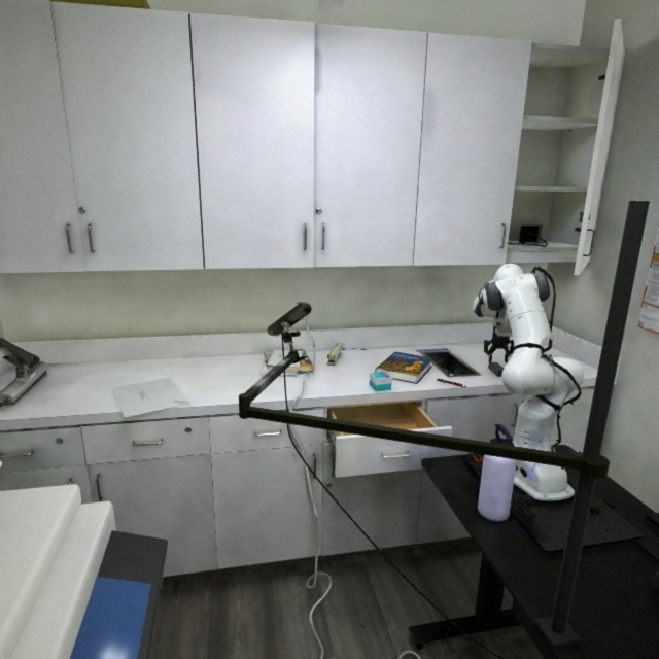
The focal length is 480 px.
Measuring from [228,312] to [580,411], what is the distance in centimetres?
170.6

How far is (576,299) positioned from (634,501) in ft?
3.905

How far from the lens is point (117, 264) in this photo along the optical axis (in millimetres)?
1880

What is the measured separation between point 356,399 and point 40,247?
4.402 ft

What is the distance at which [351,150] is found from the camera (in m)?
1.931

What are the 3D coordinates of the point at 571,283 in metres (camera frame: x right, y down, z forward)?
(1.232, -0.233, 2.438)

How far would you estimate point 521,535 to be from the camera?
1334 mm

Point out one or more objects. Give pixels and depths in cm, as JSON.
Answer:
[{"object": "cabinet door", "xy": [366, 220], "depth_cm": 202.2}, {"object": "drawer", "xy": [168, 444], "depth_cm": 183.4}, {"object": "large envelope", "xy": [159, 394], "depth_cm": 190.3}]

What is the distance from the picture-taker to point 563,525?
1.360 m

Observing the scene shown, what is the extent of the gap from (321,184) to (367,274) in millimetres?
617

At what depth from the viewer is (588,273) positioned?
2323 mm

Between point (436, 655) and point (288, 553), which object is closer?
point (436, 655)

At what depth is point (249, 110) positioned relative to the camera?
1812 mm

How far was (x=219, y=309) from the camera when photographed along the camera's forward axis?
91.91 inches

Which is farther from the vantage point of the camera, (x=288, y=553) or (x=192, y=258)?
(x=288, y=553)

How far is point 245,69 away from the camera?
1.771 metres

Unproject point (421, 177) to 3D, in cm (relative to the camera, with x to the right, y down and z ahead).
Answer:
(38.7, -63.8, 201.6)

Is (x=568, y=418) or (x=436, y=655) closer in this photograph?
(x=436, y=655)
